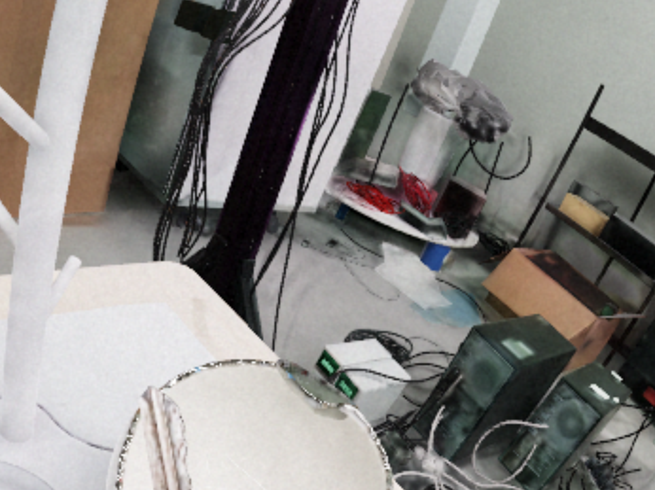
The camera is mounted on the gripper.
Looking at the white peg stand at column 35, row 443 and the computer at column 570, row 405, the camera sits closer to the white peg stand.
The real-world distance between point column 370, row 487 and the computer at column 570, row 405 is approximately 1326 mm.
As for point column 474, row 447 and point column 301, row 485, the farther away is point column 474, row 447.
The scene depth at point column 544, row 356 is 1465 mm.
Measured in 3D, the distance from the white peg stand at column 35, row 443 to point column 0, row 286 is 215 mm.
The image puts point column 517, row 386 at a depth of 1428 mm.
The image puts point column 370, row 487 at a depth of 289 mm.
